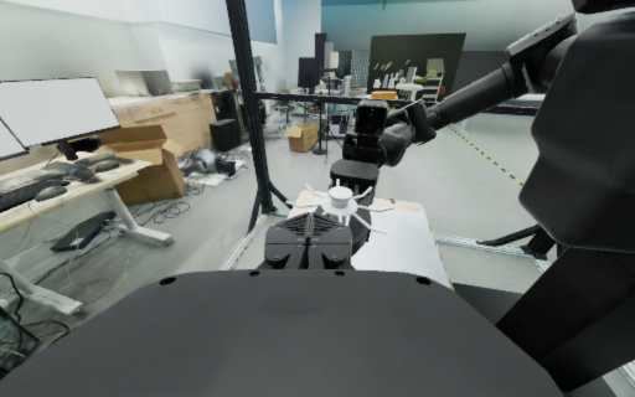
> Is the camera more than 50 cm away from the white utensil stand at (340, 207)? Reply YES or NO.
NO
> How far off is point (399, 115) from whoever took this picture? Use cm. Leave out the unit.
63.2
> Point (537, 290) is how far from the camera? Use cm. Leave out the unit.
61.5
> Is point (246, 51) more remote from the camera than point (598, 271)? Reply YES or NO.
YES
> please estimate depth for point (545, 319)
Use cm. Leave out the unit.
58.3
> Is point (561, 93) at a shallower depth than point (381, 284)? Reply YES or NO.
NO
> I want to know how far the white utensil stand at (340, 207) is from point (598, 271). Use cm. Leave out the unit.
68.7
